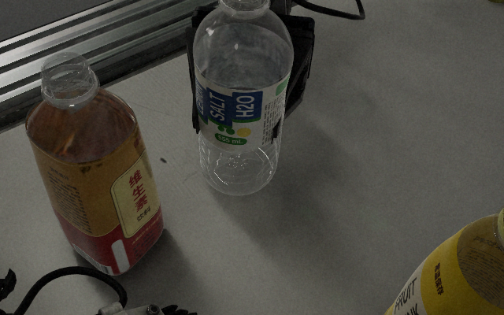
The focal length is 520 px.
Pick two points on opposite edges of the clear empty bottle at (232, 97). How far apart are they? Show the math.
Real size ≈ 6.5 cm
Endpoints: (196, 97), (284, 97)
Apparent size = 284 - 196 = 88 px
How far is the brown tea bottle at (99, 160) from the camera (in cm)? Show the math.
Real size ≈ 7.1 cm
Endpoints: (42, 179), (145, 145)
Apparent size = √((145 - 42)² + (179 - 145)²) = 108 px
Depth = focal length × real size / apparent size = 520 × 7.1 / 108 = 34.2 cm
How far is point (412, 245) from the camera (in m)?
0.435
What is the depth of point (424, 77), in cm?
56.9
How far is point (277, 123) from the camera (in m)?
0.391
